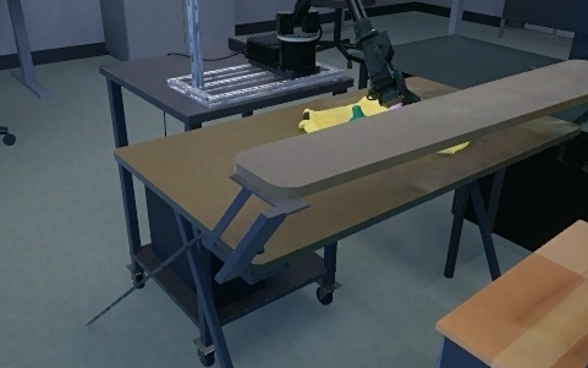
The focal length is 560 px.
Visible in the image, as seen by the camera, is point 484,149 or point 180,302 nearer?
point 484,149

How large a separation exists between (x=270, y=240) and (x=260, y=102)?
572 mm

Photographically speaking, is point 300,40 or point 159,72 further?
point 159,72

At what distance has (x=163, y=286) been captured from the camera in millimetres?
1564

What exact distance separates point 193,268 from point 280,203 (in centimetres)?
37.6

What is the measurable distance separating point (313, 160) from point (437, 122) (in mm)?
217

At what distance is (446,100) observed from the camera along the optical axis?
33.51 inches

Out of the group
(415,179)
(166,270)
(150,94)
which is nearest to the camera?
(415,179)

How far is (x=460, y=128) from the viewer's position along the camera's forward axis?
2.449 feet

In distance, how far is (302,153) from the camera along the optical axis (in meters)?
0.665

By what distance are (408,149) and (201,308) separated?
2.865ft

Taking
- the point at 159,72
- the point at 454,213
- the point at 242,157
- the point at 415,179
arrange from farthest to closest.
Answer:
the point at 454,213
the point at 159,72
the point at 415,179
the point at 242,157

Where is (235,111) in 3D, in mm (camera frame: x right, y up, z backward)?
(-126, 155, -1207)

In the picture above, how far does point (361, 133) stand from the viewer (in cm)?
72.4

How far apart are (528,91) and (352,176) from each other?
43.8cm

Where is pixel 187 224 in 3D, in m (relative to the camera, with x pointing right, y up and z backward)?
(-0.171, -0.065, -0.903)

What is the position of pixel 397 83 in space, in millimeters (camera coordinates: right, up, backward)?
(181, 174, -974)

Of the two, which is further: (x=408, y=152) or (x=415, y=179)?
(x=415, y=179)

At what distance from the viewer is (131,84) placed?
1.322 metres

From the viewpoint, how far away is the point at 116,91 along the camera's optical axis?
1477 millimetres

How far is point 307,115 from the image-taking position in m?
1.110

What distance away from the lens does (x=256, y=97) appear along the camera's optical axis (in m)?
1.241

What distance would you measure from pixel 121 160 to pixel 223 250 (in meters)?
0.319
